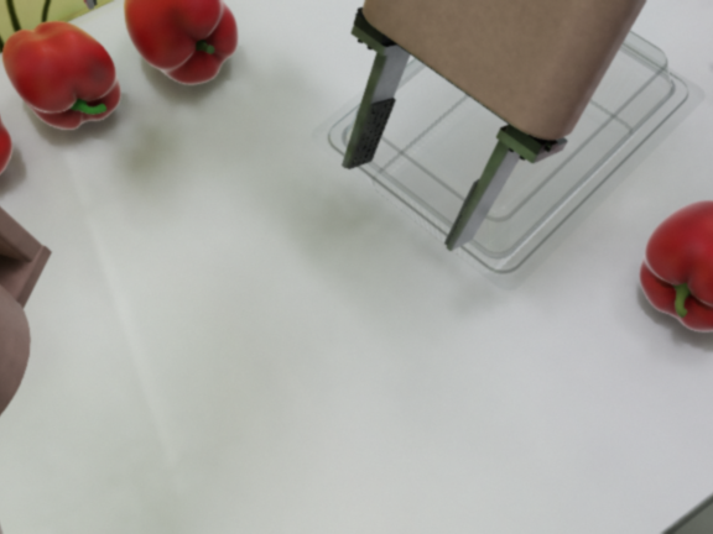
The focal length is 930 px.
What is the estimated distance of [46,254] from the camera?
325 millimetres

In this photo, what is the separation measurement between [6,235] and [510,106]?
0.285 metres

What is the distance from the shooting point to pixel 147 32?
27.41 inches

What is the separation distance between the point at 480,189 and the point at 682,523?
934 mm

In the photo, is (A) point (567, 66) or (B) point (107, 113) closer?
(A) point (567, 66)

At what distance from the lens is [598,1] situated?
1.471 feet

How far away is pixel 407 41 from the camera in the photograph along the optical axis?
1.729 feet

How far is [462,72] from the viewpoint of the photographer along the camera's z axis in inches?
20.07

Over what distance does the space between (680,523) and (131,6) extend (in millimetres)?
1020

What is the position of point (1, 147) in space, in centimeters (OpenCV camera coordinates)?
(-25.4, -8.6, 67.7)

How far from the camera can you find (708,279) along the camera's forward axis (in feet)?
1.867

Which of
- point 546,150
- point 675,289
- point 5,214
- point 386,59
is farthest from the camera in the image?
point 675,289

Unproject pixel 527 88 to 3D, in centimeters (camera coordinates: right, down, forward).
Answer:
(9.1, -9.5, 48.6)

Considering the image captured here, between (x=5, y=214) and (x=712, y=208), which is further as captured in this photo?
(x=712, y=208)

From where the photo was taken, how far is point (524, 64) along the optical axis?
0.483 metres

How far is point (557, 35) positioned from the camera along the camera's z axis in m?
0.465

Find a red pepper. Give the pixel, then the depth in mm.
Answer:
(61,93), 679 mm

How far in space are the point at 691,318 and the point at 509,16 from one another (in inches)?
9.63
